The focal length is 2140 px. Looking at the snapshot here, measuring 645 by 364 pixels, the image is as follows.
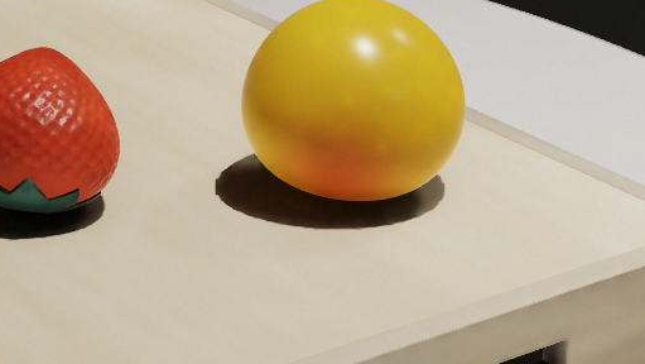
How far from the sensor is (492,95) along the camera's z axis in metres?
0.813

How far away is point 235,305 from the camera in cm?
52.1

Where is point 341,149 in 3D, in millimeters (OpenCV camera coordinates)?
(5, -8, 555)

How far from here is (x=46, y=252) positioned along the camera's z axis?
0.549m

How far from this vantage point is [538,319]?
20.68 inches

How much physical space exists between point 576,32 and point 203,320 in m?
0.405

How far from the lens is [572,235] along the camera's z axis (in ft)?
1.841

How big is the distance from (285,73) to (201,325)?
8.2 centimetres

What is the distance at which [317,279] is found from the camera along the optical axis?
53.5 centimetres

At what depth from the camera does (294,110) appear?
557 mm

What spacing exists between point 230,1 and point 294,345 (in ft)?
0.868

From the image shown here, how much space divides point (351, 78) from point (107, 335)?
99 millimetres

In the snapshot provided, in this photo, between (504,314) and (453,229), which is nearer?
(504,314)

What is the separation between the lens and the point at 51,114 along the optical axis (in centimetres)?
55.1

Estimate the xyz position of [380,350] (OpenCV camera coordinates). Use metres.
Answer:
(0.013, 0.039, 0.498)

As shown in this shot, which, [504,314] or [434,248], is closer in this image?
[504,314]
